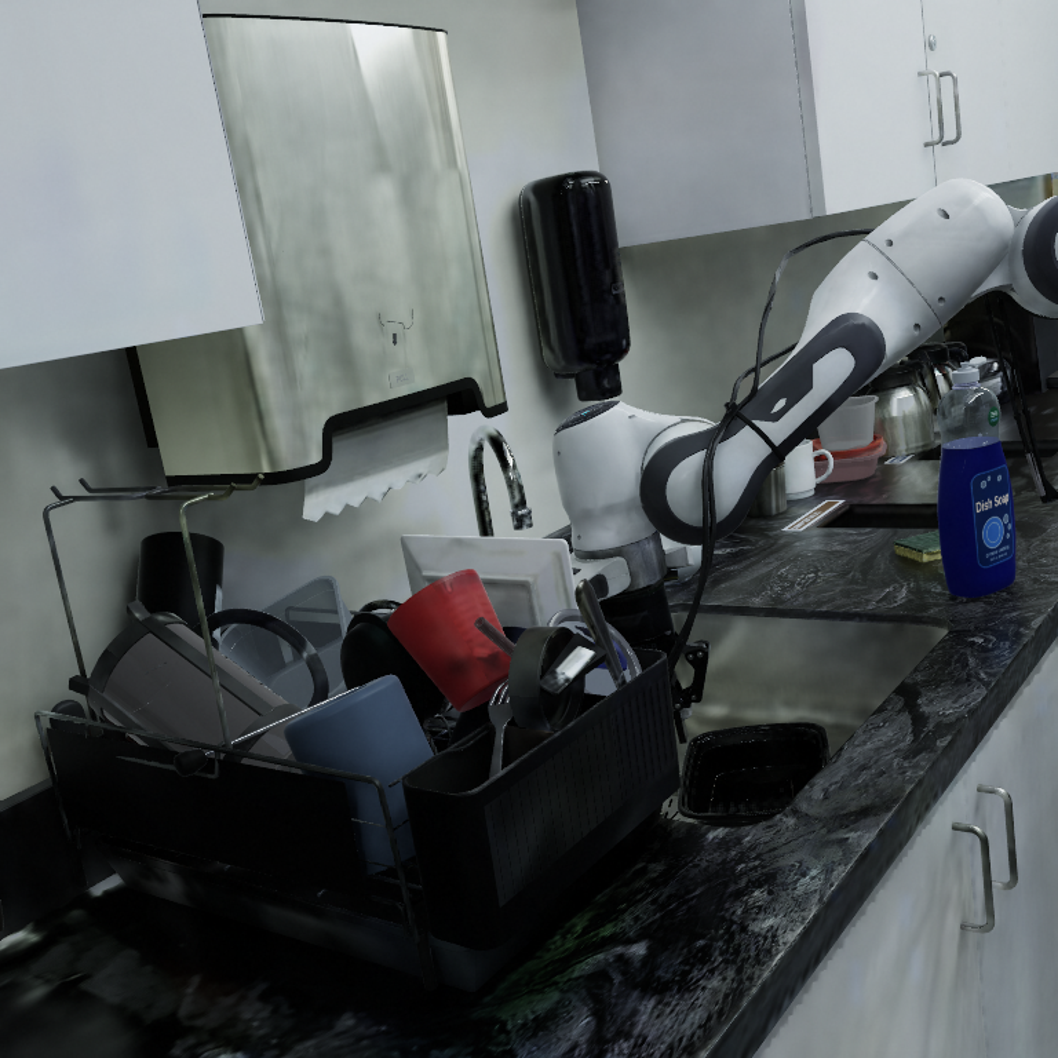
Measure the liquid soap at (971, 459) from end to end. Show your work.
Actual size ≈ 24.8 cm
Endpoints: (966, 383), (981, 596)
Size in pixels = √((981 - 966)² + (596 - 383)²) = 214 px
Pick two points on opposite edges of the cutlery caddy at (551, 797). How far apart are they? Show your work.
Actual size ≈ 11.6 cm
Endpoints: (504, 731), (596, 861)
Size in pixels = √((596 - 504)² + (861 - 731)²) = 159 px
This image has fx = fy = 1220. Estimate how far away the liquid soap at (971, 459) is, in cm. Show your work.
Distance = focal length × actual size / size in pixels = 1220 × 24.8 / 214 = 141.4 cm
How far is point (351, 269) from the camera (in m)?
1.05
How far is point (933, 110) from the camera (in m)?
1.87
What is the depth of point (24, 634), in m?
1.03
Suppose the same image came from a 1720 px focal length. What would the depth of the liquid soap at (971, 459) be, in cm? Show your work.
Distance = focal length × actual size / size in pixels = 1720 × 24.8 / 214 = 199.3 cm
